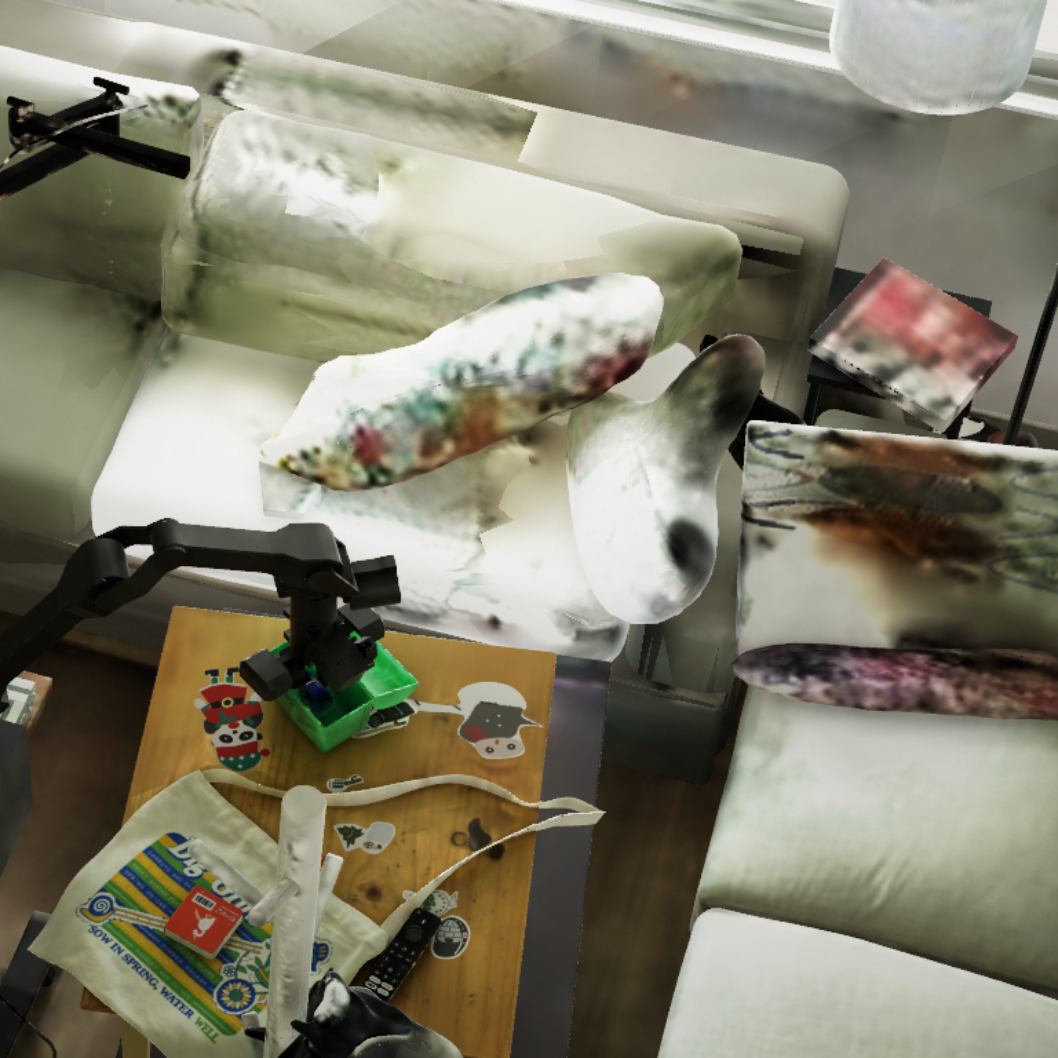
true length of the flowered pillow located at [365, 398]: 67 cm.
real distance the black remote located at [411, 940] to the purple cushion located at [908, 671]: 121 cm.
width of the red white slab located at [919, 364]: 27 cm.
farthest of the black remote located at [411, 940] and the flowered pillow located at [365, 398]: The flowered pillow.
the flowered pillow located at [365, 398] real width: 20 cm.
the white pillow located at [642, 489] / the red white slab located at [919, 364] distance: 55 cm.
